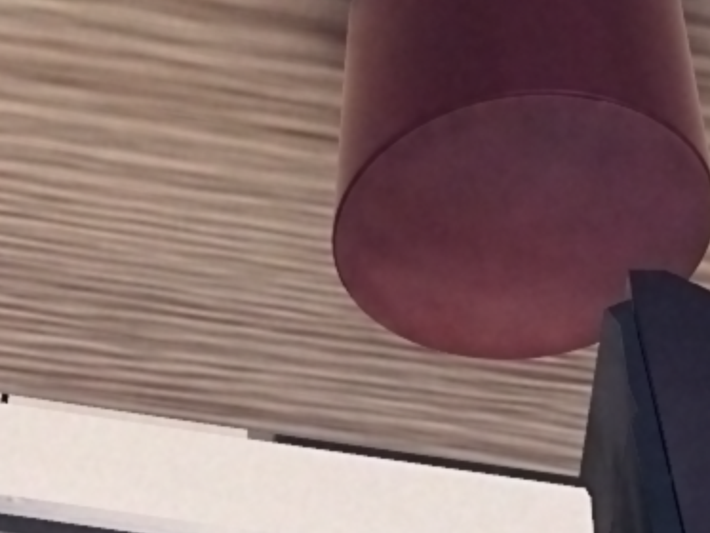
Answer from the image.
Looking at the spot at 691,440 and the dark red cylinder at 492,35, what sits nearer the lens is the spot at 691,440.
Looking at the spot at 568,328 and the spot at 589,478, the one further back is the spot at 568,328.
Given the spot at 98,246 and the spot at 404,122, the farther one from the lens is the spot at 98,246.
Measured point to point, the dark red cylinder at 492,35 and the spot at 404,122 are 1.3 cm apart.
